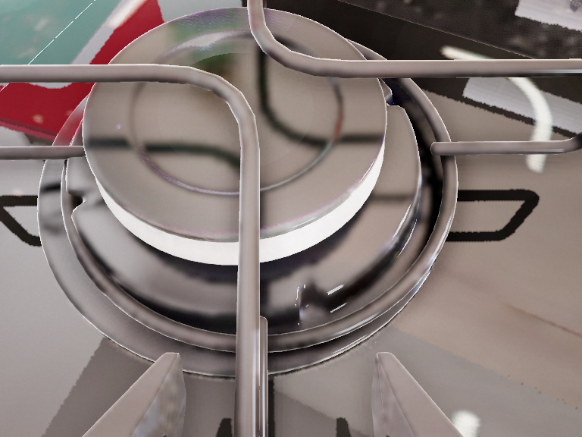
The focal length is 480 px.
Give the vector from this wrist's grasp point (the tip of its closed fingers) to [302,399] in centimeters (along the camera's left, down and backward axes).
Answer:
(-0.6, 1.9, -3.7)

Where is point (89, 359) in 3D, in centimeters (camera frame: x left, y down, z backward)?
(5.9, 4.1, -14.2)

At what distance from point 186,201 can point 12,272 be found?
7.1cm

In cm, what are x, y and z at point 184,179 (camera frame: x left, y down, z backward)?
(2.9, -1.1, -13.3)

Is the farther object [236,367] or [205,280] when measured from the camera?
[205,280]

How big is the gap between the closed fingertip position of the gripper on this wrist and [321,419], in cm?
4.3

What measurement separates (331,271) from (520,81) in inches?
4.86

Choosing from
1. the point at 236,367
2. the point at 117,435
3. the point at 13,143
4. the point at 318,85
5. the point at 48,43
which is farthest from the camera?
the point at 48,43

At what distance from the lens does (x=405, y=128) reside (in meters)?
0.165

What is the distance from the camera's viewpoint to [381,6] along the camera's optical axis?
228mm

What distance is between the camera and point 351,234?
0.475 feet

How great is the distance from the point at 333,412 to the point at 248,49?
11.5cm

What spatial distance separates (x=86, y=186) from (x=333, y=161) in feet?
0.261

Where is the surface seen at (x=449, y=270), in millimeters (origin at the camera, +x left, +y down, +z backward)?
(-51, 17, -156)

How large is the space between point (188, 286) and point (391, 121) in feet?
0.288

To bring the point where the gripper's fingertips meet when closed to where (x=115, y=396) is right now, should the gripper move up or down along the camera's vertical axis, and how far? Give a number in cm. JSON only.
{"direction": "down", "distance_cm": 1.9}

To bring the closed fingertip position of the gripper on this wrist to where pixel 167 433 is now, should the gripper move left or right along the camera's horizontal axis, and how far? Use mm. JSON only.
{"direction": "left", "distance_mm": 20}

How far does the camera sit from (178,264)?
0.459 feet

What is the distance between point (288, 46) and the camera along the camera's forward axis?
159mm

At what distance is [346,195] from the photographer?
5.10 inches

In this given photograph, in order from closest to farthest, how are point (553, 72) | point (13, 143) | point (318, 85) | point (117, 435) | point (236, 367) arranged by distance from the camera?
point (117, 435) < point (236, 367) < point (553, 72) < point (318, 85) < point (13, 143)

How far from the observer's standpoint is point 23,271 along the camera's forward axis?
15.6 centimetres

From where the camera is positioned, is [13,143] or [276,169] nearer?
[276,169]

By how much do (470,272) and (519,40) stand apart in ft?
0.402

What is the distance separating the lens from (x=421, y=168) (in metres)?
0.169

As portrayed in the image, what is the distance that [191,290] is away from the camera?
0.136 meters
